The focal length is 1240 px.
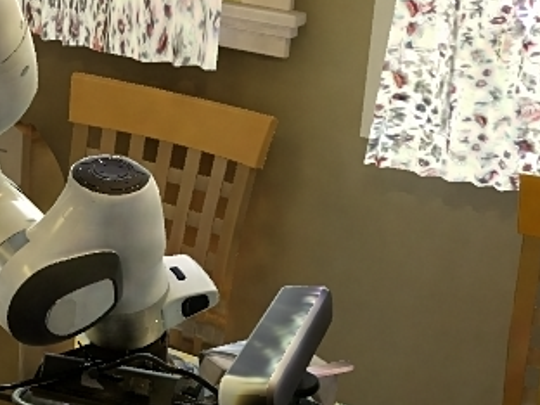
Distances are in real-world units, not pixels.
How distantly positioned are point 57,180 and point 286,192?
0.795 meters

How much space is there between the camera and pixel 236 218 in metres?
2.178

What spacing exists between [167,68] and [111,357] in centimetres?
123.8

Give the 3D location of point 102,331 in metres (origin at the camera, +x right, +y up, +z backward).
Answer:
(-0.154, -0.118, -1.141)

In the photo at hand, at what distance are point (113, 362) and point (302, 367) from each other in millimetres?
310

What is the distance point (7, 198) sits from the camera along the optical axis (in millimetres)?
1103

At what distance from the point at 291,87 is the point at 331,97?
78 mm

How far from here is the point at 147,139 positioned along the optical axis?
237.9cm

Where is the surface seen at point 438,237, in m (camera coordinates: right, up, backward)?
(0.289, -0.060, -2.164)

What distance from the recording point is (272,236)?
2.313 m

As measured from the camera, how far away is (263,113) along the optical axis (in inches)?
88.57

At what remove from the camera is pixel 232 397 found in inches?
30.91

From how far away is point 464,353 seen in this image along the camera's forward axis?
7.226 ft

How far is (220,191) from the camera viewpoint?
2.206m

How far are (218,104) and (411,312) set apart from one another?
1.646 ft

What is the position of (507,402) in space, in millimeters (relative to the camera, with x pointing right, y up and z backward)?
(374, -314, -2006)

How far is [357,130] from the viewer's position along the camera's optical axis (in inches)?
85.68
